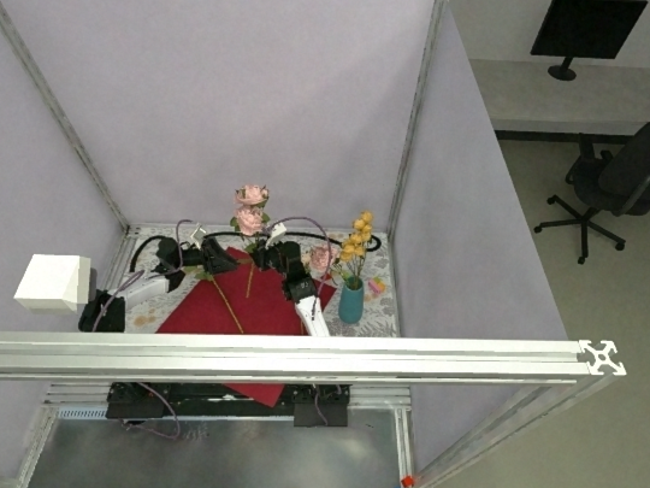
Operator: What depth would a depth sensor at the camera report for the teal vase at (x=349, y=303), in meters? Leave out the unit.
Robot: 1.43
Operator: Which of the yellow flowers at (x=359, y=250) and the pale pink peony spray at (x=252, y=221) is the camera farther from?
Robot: yellow flowers
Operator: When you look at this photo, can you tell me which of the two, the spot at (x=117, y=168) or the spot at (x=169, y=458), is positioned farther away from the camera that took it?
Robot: spot at (x=117, y=168)
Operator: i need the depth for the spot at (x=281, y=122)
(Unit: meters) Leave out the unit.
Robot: 1.46
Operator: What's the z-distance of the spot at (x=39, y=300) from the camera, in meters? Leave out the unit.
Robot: 0.45
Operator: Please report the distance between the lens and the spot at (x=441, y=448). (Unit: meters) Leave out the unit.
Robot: 0.98
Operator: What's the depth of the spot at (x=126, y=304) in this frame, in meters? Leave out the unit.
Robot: 1.10
